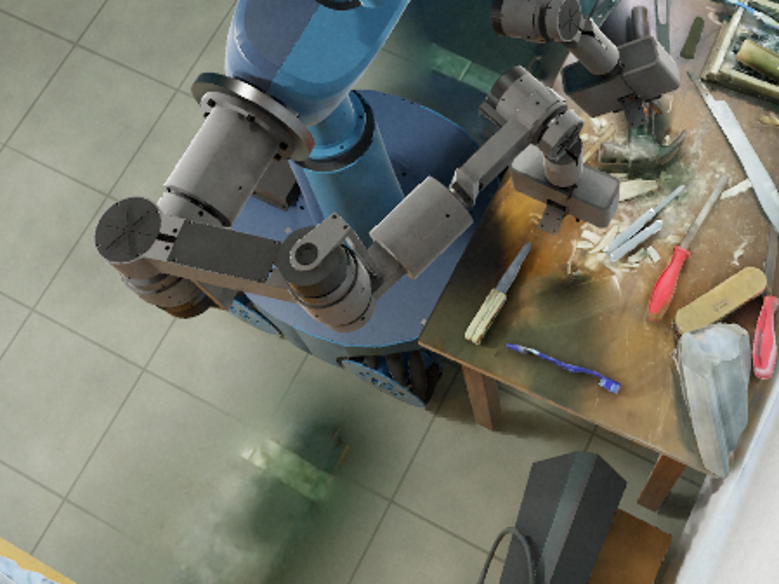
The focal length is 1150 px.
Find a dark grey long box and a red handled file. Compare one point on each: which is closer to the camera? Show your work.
Dark grey long box: at (576, 525), depth ≈ 180.6 cm
Red handled file: at (660, 307), depth ≈ 162.3 cm
Compare the depths: 162.3 < 180.6
Closer to the camera: red handled file
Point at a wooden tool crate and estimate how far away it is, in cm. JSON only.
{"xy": [757, 82], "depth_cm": 173.6}
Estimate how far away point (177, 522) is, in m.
2.299
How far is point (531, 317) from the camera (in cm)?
165.7
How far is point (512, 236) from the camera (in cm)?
171.1
